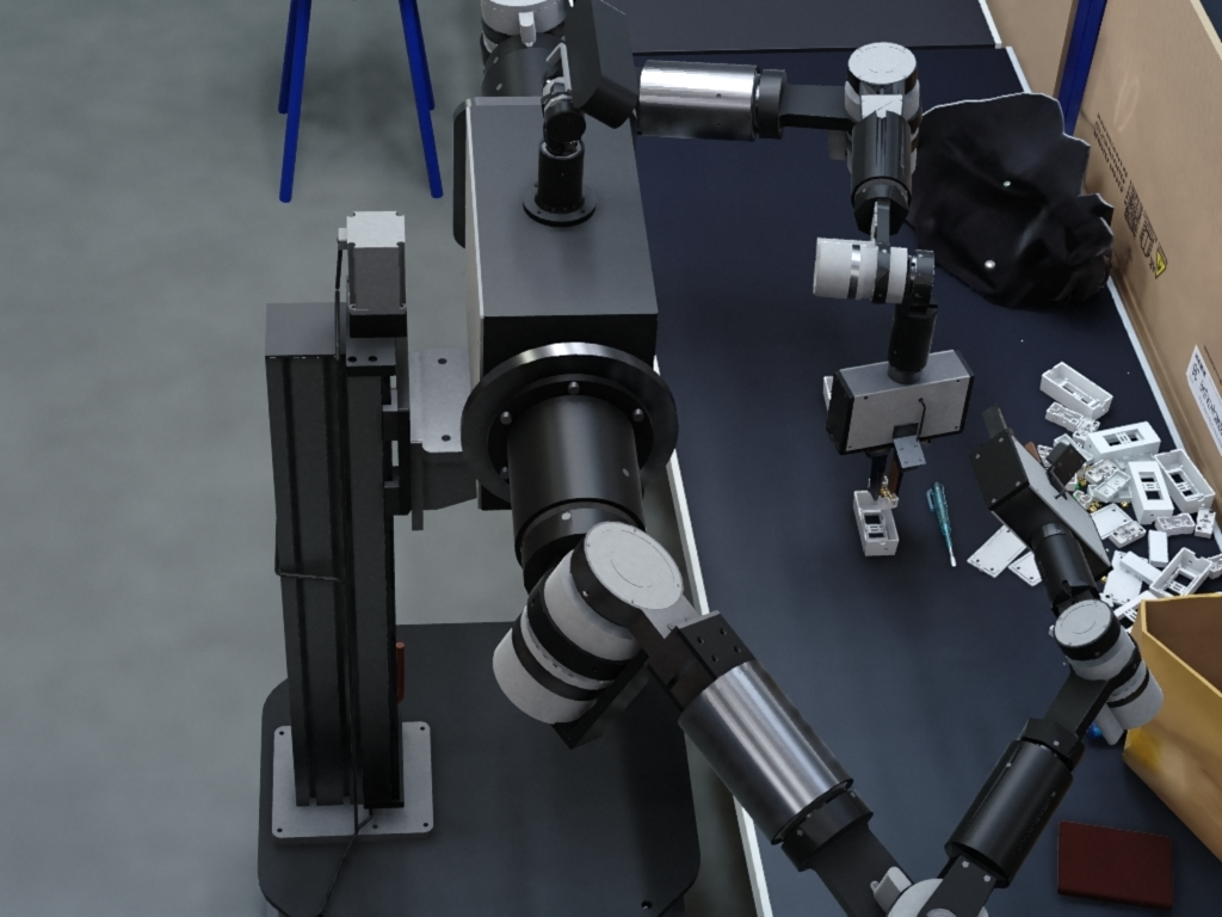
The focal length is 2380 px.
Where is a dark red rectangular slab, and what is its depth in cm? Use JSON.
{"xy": [1105, 871], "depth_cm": 229.2}
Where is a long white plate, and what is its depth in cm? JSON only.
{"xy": [1000, 547], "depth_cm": 261.6}
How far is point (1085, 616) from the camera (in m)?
2.053
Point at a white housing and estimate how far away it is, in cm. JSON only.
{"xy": [864, 502], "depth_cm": 264.9}
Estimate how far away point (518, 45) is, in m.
2.600
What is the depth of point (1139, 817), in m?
2.357
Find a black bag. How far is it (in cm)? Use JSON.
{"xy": [1001, 179], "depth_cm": 293.1}
